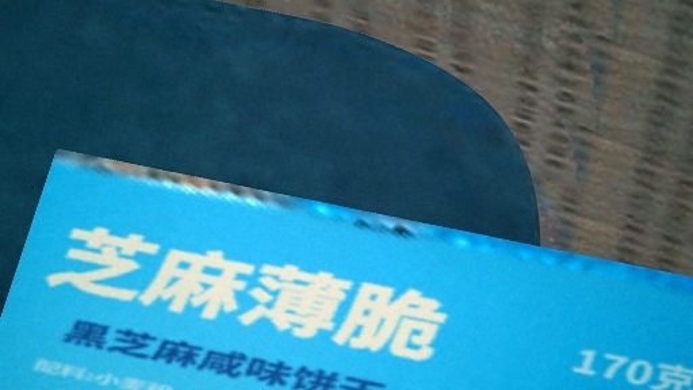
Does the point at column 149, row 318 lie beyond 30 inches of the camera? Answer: no
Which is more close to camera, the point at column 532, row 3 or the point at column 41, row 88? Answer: the point at column 41, row 88
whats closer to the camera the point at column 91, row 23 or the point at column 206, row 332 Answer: the point at column 206, row 332
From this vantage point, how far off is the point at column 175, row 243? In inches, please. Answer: around 17.0 inches
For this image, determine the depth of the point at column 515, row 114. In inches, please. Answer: around 45.3 inches
